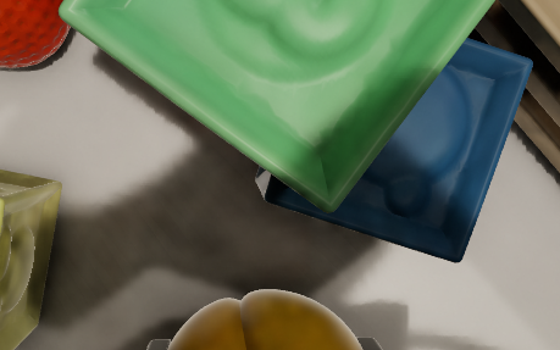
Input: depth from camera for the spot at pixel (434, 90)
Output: about 14.7 cm
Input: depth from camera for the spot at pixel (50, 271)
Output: about 19.4 cm
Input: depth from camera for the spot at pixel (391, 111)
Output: about 9.2 cm
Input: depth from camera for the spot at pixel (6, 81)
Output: about 18.8 cm
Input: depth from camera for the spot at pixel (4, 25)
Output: about 14.8 cm
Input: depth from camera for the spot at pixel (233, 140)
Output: about 9.0 cm
